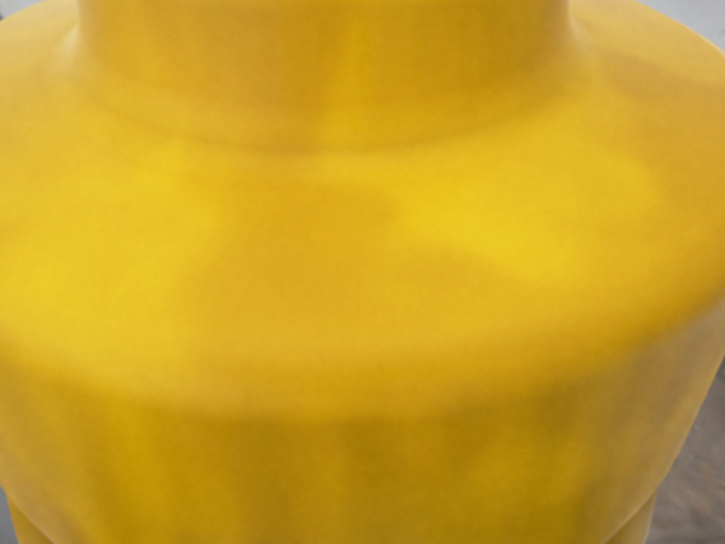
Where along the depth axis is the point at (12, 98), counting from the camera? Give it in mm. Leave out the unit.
41
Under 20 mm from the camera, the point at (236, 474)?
No.
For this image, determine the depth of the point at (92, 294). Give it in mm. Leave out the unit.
30
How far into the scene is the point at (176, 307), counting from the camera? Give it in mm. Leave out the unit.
29
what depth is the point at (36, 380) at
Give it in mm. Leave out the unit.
30
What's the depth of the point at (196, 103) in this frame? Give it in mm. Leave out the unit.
35
